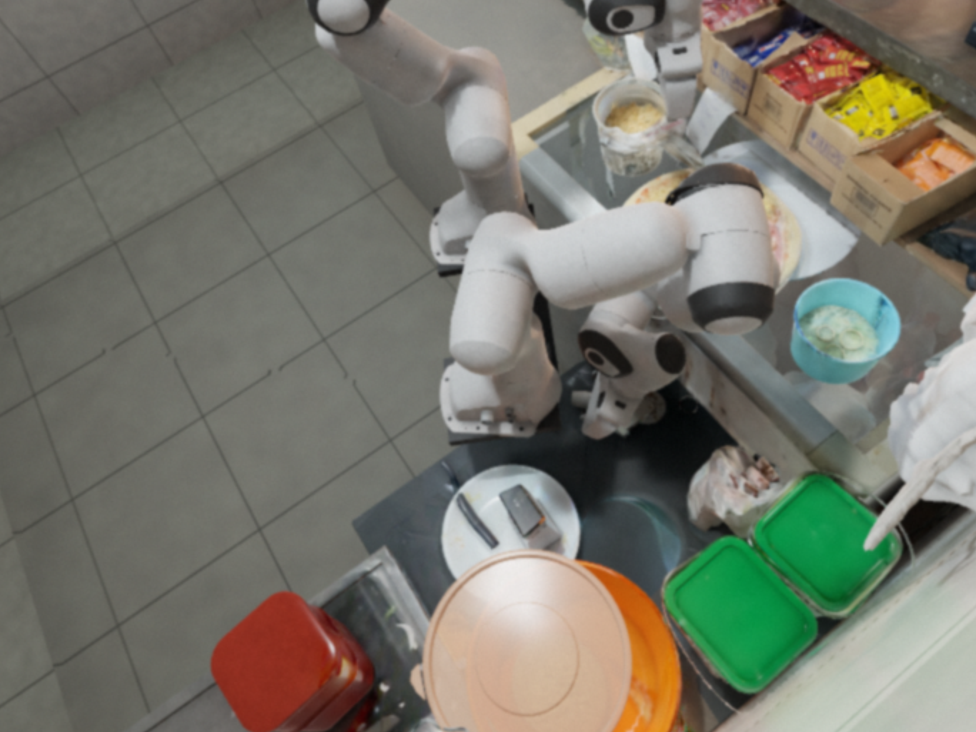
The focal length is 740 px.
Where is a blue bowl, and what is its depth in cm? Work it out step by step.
Position in the image: (875, 307)
Edge pixels: (845, 278), (845, 383)
Size in pixels = 383 − 278 = 105 px
Real size ≈ 18.1 cm
Distance = focal length × real size ÷ size in pixels = 740 × 18.1 ÷ 105 = 127.6 cm
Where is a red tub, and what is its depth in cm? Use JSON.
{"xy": [300, 651], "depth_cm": 102.4}
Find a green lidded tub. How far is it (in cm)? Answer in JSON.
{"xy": [811, 607], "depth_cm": 118.1}
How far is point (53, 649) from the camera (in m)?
2.131
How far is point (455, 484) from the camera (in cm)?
145.4
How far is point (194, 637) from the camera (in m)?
2.097
